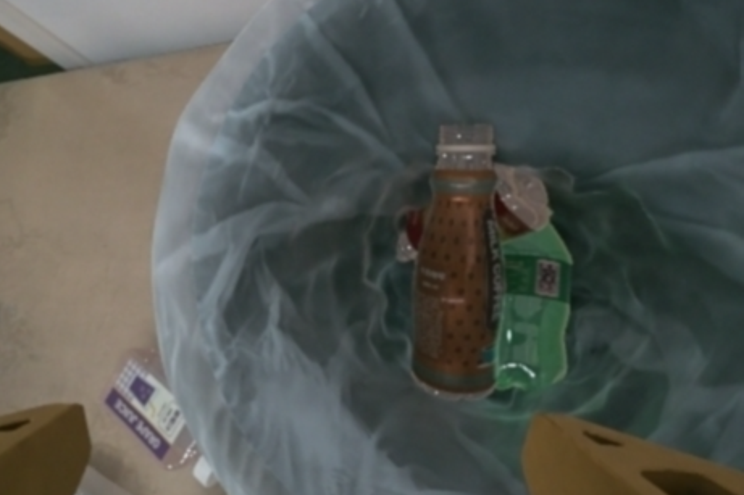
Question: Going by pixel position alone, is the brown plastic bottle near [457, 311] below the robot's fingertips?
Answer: no

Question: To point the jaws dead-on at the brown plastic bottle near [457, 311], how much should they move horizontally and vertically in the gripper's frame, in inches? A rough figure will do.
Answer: 3 inches to the right, 3 inches down

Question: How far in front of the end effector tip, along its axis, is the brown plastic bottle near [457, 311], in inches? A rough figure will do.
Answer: 6 inches

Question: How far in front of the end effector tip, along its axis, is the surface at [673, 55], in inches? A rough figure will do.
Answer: 5 inches

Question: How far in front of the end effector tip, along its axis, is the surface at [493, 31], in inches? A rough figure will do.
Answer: 6 inches

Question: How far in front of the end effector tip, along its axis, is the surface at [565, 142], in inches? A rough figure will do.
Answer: 8 inches

